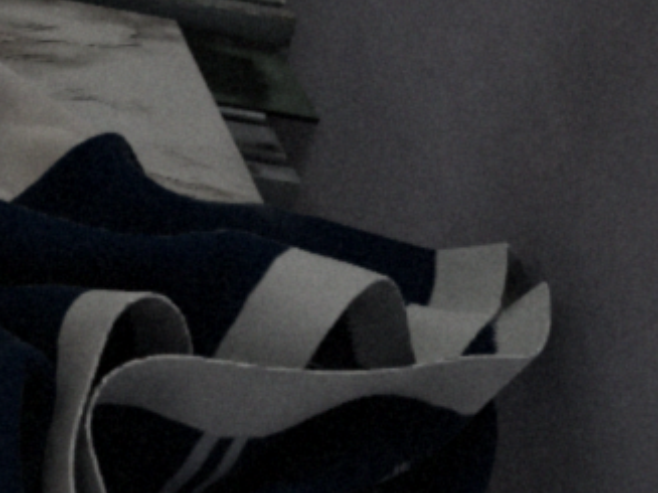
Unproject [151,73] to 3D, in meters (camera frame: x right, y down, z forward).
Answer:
(-0.055, -0.054, 0.627)

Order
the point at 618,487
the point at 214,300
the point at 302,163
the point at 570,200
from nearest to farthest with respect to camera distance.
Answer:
the point at 214,300, the point at 618,487, the point at 570,200, the point at 302,163

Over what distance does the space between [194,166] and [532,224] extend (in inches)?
4.17

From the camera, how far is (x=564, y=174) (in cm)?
50.8

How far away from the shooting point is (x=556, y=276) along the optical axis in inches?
19.80

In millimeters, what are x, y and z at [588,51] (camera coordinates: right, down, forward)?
(65, -49, 507)

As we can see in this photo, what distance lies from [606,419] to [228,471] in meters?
0.120

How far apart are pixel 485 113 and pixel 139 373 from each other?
0.729 ft

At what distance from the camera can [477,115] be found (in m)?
0.563

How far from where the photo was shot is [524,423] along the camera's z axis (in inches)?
19.92

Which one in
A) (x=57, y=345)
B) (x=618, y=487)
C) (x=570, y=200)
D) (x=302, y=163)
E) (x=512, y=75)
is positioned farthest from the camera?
(x=302, y=163)

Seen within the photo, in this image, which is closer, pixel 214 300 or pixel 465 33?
pixel 214 300

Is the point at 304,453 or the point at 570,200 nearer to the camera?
the point at 304,453

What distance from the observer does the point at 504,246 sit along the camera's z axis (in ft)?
1.649

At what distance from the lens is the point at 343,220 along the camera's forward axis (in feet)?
2.118

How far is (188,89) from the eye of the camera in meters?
0.624

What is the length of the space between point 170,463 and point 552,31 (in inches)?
7.87

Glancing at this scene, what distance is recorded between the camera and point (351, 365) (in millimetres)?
442

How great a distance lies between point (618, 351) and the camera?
468 millimetres

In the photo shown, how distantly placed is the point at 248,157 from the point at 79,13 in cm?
7.3

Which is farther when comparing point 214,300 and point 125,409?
point 214,300

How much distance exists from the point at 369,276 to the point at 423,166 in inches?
7.65

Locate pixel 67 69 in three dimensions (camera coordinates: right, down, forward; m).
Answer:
(-0.079, -0.053, 0.610)
